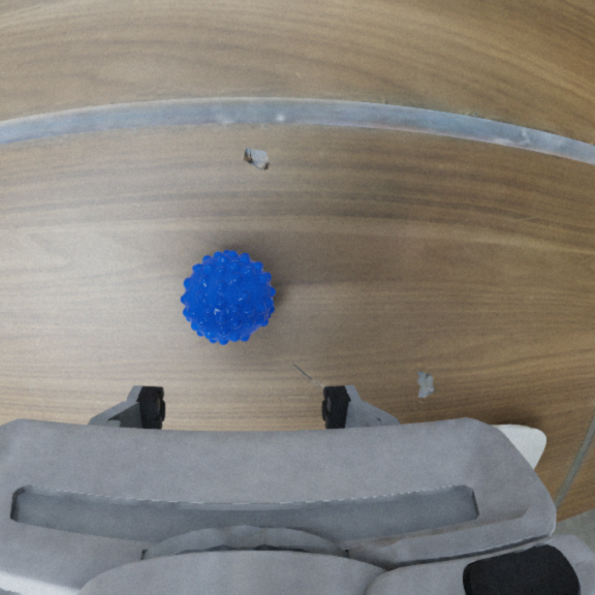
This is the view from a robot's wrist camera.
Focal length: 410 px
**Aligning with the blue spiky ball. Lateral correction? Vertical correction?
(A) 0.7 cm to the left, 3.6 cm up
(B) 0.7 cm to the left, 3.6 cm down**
(A) 0.7 cm to the left, 3.6 cm up

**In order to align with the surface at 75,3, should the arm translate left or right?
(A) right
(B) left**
(B) left

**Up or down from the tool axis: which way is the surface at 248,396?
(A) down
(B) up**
(A) down

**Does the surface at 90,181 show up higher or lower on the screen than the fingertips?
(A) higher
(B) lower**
(A) higher

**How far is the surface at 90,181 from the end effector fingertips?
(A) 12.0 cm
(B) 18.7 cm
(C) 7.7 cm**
(B) 18.7 cm

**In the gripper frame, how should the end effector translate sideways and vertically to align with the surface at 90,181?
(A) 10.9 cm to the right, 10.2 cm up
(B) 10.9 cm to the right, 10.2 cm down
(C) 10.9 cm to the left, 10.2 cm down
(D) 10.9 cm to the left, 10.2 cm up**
(D) 10.9 cm to the left, 10.2 cm up

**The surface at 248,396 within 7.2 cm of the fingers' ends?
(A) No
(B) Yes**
(A) No

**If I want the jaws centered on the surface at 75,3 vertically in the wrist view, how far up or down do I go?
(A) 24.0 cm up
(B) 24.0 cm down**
(A) 24.0 cm up

